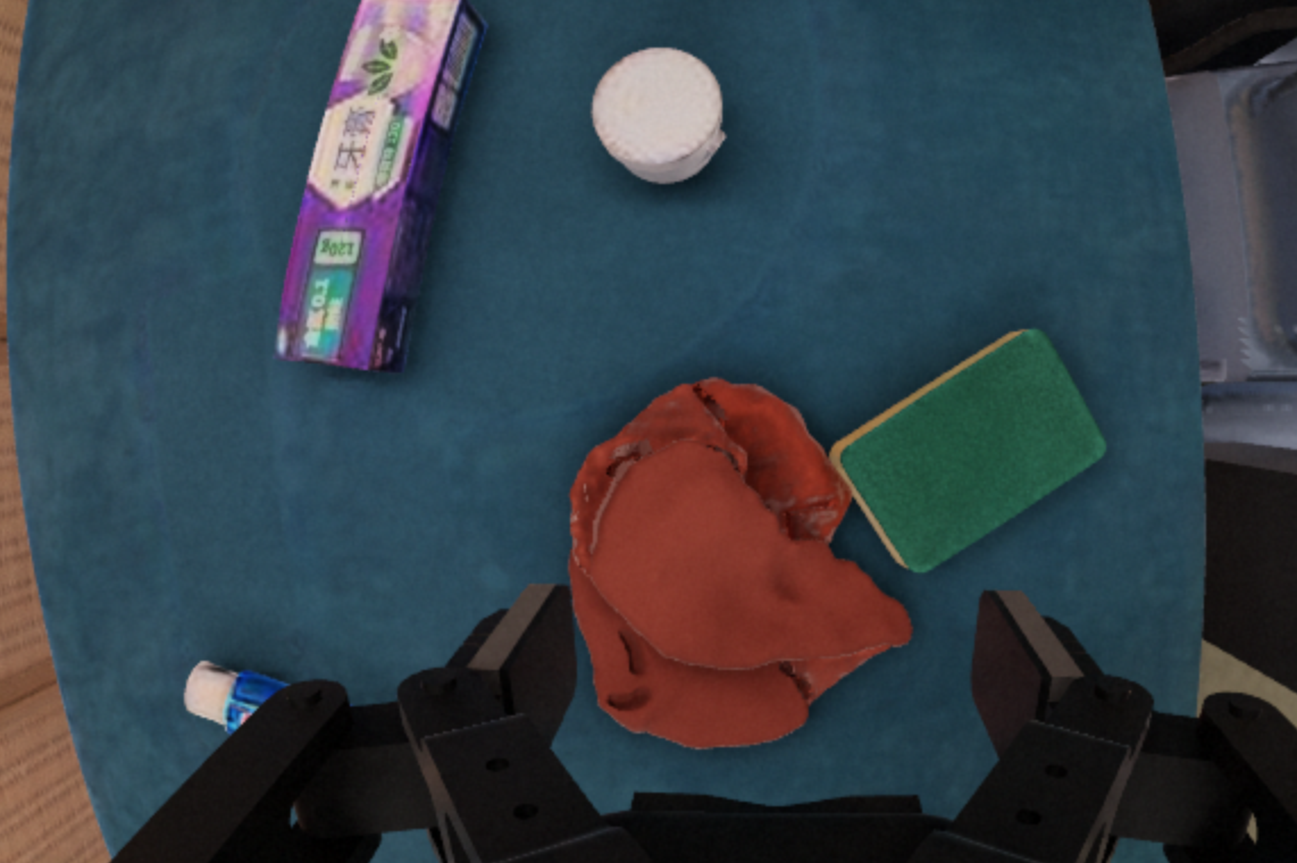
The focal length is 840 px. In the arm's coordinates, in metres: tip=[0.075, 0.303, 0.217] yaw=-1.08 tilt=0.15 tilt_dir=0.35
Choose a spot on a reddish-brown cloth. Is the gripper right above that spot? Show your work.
Reddish-brown cloth: at (705, 530)
Spot straight below the gripper: (762, 493)
Gap right in the picture: about -0.024 m
Gap up in the picture: about -0.012 m
Picture right, in the arm's axes = (cos(yaw), sin(yaw)) = (cos(-1.08), sin(-1.08)) = (0.471, -0.882)
Picture up, in the arm's axes = (-sin(yaw), cos(yaw)) = (0.882, 0.471)
Move = gap right * picture right + gap up * picture up = -0.024 * (0.471, -0.882) + (-0.012) * (0.882, 0.471) = (-0.022, 0.016) m
Target = tip + move = (0.075, 0.303) + (-0.022, 0.016) = (0.053, 0.319) m
Distance to move = sqrt((-0.022)^2 + 0.016^2) = 0.027 m
Lined up (within 0.02 m)? 0.027 >= 0.02, so no
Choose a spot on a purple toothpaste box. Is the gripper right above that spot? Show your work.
Purple toothpaste box: at (434, 62)
Spot straight below the gripper: (762, 493)
Gap right in the picture: about -0.152 m
Gap up in the picture: about 0.202 m
Picture right, in the arm's axes = (cos(yaw), sin(yaw)) = (cos(-1.08), sin(-1.08)) = (0.471, -0.882)
Picture up, in the arm's axes = (-sin(yaw), cos(yaw)) = (0.882, 0.471)
Move = gap right * picture right + gap up * picture up = -0.152 * (0.471, -0.882) + 0.202 * (0.882, 0.471) = (0.107, 0.229) m
Target = tip + move = (0.075, 0.303) + (0.107, 0.229) = (0.182, 0.532) m
Distance to move = sqrt(0.107^2 + 0.229^2) = 0.253 m
Lined up (within 0.02 m)? 0.253 >= 0.02, so no
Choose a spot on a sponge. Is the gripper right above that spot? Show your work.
Sponge: at (1005, 391)
Spot straight below the gripper: (762, 493)
Gap right in the picture: about 0.106 m
Gap up in the picture: about 0.050 m
Picture right, in the arm's axes = (cos(yaw), sin(yaw)) = (cos(-1.08), sin(-1.08)) = (0.471, -0.882)
Picture up, in the arm's axes = (-sin(yaw), cos(yaw)) = (0.882, 0.471)
Move = gap right * picture right + gap up * picture up = 0.106 * (0.471, -0.882) + 0.050 * (0.882, 0.471) = (0.094, -0.070) m
Target = tip + move = (0.075, 0.303) + (0.094, -0.070) = (0.169, 0.233) m
Distance to move = sqrt(0.094^2 + (-0.070)^2) = 0.117 m
Lined up (within 0.02 m)? 0.117 >= 0.02, so no
